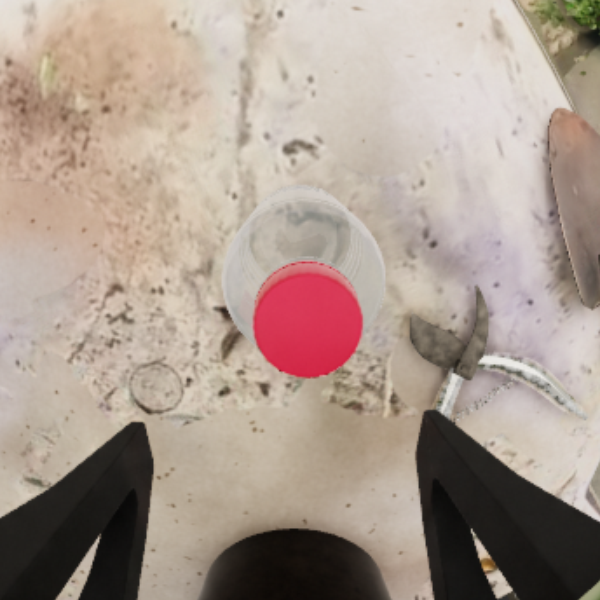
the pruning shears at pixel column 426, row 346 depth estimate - 35.4 centimeters.
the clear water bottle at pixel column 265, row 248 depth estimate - 18.0 centimeters.
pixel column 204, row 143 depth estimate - 32.4 centimeters.
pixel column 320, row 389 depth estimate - 36.7 centimeters.
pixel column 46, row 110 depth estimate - 31.6 centimeters.
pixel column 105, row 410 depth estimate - 36.9 centimeters.
